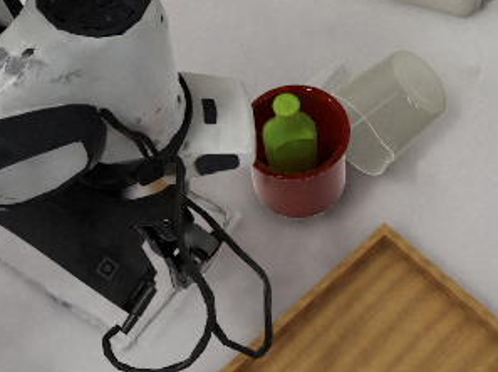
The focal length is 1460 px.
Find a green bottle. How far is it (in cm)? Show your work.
Position in the image: (282, 138)
Edge pixels: (263, 134), (316, 134)
Size in pixels = 316 - 263 = 53 px
True size ~ 4.3 cm
Depth = focal length * true size / size in pixels = 1460 * 4.3 / 53 = 118.5 cm
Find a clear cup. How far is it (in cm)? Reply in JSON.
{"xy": [406, 98], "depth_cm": 120.8}
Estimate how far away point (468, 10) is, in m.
1.31
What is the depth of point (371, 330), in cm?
117.9
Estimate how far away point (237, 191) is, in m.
1.26
